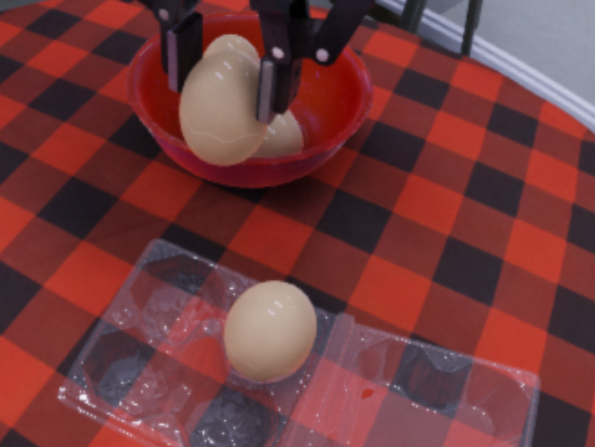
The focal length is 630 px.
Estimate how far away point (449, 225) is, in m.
0.400
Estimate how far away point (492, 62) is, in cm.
172.5
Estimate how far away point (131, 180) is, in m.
0.422
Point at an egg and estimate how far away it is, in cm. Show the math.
Location: (207, 122)
Edges: (214, 52), (228, 164)
Span in the image = √((228 - 214)² + (164 - 52)²) = 113 px
Actual span ≈ 5.5 cm
Depth = focal length × actual span / span in the image = 630 × 5.5 / 113 = 30.7 cm
